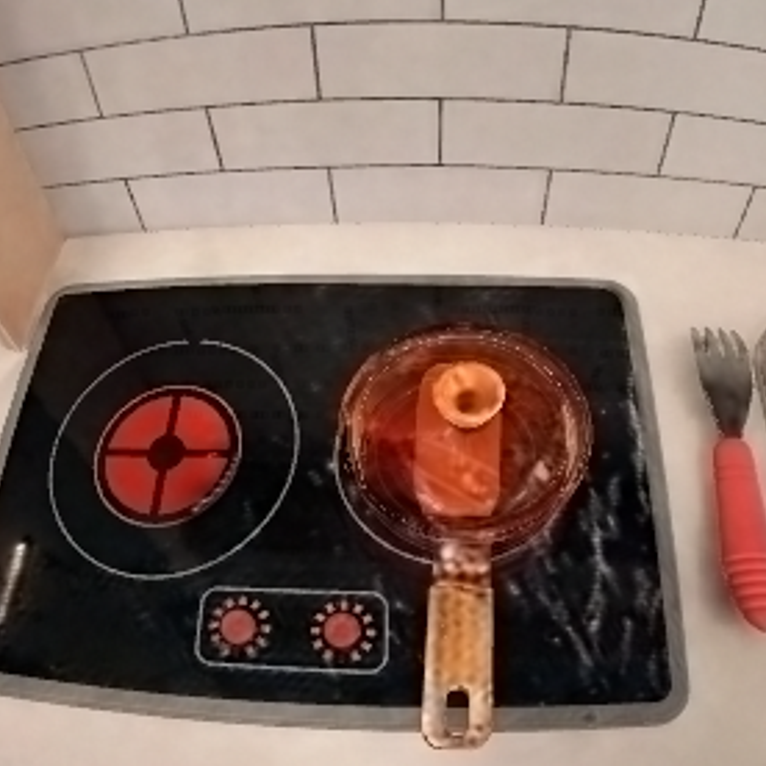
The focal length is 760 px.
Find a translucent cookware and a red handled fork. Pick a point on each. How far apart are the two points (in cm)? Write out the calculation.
Translucent cookware: at (406, 428), depth ~ 24.8 cm
Red handled fork: at (742, 553), depth ~ 26.0 cm
Gap in the image plane ~ 12.8 cm
Depth gap = 26.0 - 24.8 = 1.2 cm
Distance = sqrt(gap in the image plane**2 + depth gap**2) = sqrt(12.8**2 + 1.2**2) = 12.9 cm
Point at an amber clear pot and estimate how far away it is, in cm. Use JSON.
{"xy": [456, 634], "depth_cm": 22.9}
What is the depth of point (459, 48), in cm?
26.5
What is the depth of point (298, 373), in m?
0.30
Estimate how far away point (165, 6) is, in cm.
24.0
